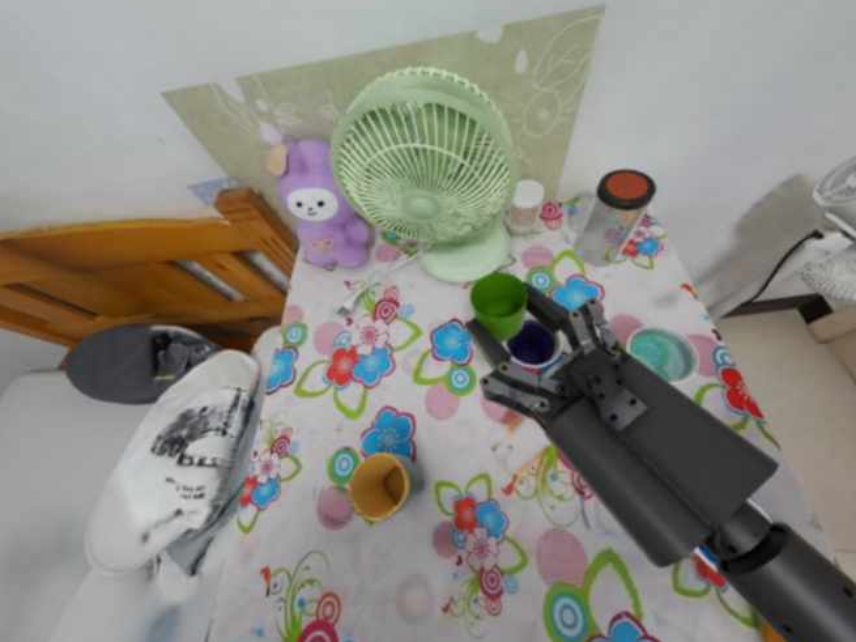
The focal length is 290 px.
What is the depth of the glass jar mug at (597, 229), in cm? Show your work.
True size ≈ 10.9 cm
Edges: (566, 222), (629, 237)
Size in pixels = √((629 − 566)² + (237 − 222)²) = 65 px
Depth = focal length × true size ÷ size in pixels = 290 × 10.9 ÷ 65 = 48.6 cm
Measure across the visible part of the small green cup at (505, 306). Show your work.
True size ≈ 6.0 cm
Edges: (479, 279), (523, 324)
Size in pixels = √((523 − 479)² + (324 − 279)²) = 63 px
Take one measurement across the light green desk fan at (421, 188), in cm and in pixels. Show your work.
True size ≈ 22.2 cm
Edges: (341, 193), (517, 184)
Size in pixels = √((517 − 341)² + (193 − 184)²) = 176 px
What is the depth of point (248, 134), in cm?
47.5
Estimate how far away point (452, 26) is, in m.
0.371
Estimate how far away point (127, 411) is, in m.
0.765
